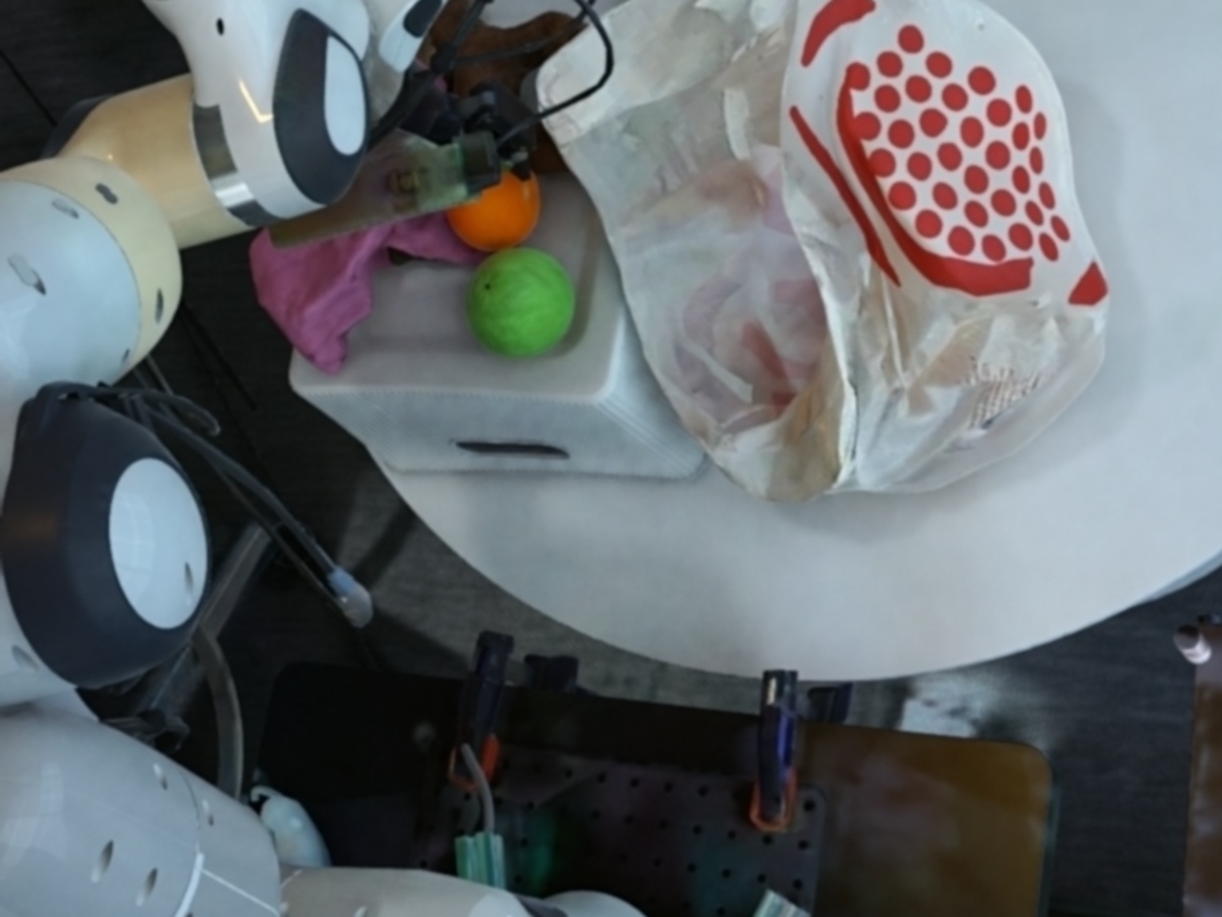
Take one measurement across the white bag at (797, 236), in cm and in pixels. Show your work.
True size ~ 32.6 cm
Edge pixels: (631, 310), (1064, 120)
Size in the image = sqrt((1064 - 631)**2 + (310 - 120)**2) = 473 px
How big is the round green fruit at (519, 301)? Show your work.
True size ~ 7.6 cm
Edge pixels: (519, 248), (519, 357)
Size in the image = 357 - 248 = 109 px
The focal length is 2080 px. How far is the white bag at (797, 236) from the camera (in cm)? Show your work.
Depth = focal length * true size / size in the image = 2080 * 32.6 / 473 = 143.4 cm
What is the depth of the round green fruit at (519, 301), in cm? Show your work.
Depth = focal length * true size / size in the image = 2080 * 7.6 / 109 = 145.0 cm
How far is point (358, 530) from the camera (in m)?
2.593
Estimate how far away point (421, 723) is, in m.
1.518
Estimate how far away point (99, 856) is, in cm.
84.8
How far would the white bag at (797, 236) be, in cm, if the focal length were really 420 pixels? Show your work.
Depth = focal length * true size / size in the image = 420 * 32.6 / 473 = 28.9 cm
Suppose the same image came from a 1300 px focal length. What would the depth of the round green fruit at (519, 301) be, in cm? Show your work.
Depth = focal length * true size / size in the image = 1300 * 7.6 / 109 = 90.6 cm
